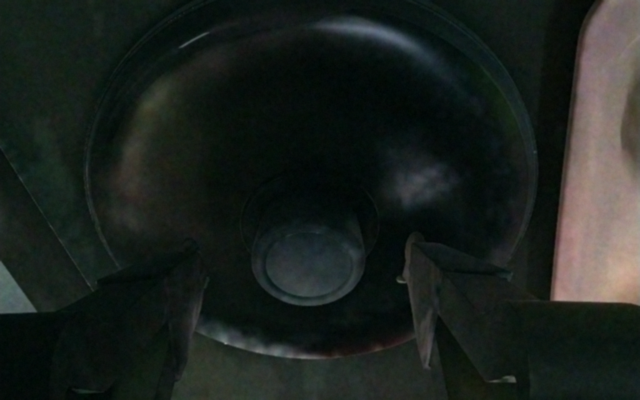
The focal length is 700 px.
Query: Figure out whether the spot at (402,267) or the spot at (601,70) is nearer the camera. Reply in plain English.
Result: That's the spot at (601,70).
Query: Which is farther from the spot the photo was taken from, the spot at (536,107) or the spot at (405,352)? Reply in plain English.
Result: It's the spot at (405,352).
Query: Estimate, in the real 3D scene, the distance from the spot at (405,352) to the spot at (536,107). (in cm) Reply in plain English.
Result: Somewhere around 9.2 centimetres.
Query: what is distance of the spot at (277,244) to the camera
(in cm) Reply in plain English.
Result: I'd say 15.7 centimetres.
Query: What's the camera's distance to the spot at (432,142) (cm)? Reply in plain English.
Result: 16.0 centimetres or so.
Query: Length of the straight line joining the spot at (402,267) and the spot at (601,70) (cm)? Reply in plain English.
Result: roughly 6.8 centimetres
